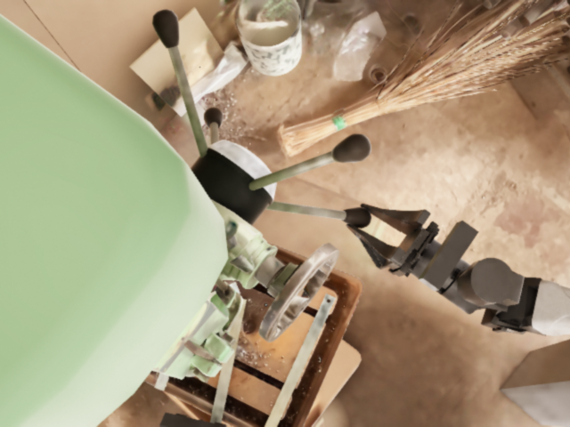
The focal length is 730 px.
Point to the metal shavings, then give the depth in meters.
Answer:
[248, 347], 1.321 meters

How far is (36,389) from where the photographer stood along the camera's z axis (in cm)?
44.1

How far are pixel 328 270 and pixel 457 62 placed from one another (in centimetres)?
150.4

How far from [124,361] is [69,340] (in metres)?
0.088

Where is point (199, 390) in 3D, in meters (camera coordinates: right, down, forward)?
(-0.156, 0.323, 1.327)

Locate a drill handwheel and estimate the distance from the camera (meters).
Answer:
[287, 302], 0.790 meters

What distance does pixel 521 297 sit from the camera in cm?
98.8

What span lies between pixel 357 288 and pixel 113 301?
36.18 inches

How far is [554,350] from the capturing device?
176.4 centimetres

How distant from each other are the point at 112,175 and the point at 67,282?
0.073 meters

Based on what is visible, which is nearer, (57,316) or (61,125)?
(57,316)

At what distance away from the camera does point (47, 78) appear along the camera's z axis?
48.5cm

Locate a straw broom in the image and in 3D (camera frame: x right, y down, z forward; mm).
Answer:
(305, 137), at (63, -229, 2205)

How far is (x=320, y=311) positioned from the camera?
4.345ft

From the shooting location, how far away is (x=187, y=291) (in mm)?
550

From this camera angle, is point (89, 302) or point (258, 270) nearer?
point (89, 302)

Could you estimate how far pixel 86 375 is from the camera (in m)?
0.473

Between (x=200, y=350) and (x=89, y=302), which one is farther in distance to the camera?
(x=200, y=350)

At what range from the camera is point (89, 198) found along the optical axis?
0.460 meters

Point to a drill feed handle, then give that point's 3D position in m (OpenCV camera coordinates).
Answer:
(245, 196), at (-0.049, -0.021, 0.899)

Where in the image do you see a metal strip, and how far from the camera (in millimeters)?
(312, 332), 1316 millimeters

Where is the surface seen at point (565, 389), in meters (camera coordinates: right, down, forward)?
(0.560, 0.351, 1.473)
